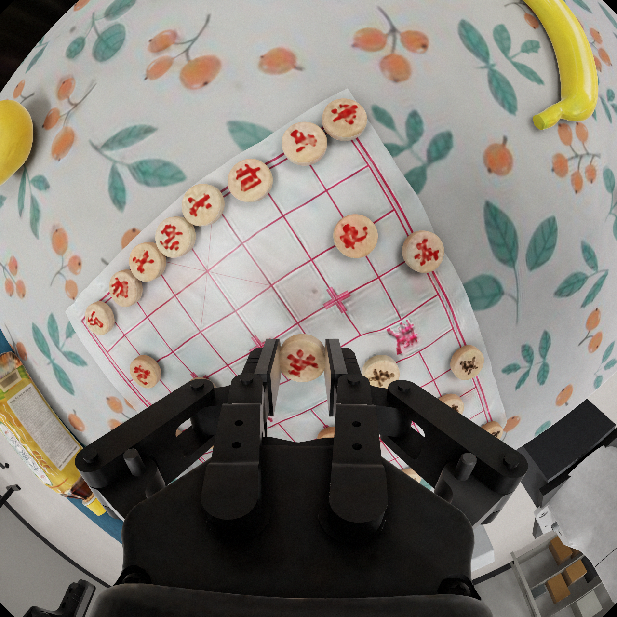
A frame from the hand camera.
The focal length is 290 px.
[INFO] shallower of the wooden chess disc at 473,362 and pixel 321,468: pixel 321,468
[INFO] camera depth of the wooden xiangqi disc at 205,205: 15 centimeters
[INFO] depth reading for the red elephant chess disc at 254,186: 15 centimeters
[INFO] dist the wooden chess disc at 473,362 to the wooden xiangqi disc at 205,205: 20 centimeters
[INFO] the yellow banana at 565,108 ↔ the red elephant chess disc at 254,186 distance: 23 centimeters
